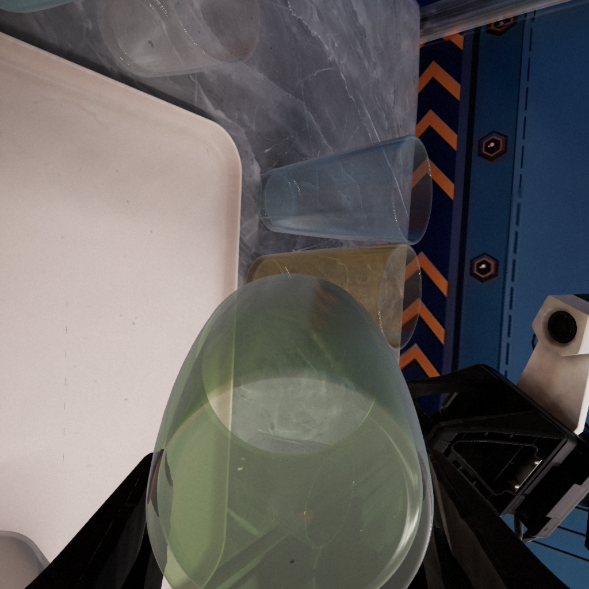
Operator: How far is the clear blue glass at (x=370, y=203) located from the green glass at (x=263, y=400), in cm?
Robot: Approx. 26.2 cm.
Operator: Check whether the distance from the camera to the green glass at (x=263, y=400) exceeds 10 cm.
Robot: No.
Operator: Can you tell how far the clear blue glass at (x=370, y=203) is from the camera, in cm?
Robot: Approx. 31.4 cm.
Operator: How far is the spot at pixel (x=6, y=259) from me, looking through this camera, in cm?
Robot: Approx. 23.2 cm.
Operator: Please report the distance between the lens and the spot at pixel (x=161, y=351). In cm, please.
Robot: Approx. 31.8 cm.
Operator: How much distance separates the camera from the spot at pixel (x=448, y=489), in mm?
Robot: Approx. 78 mm.
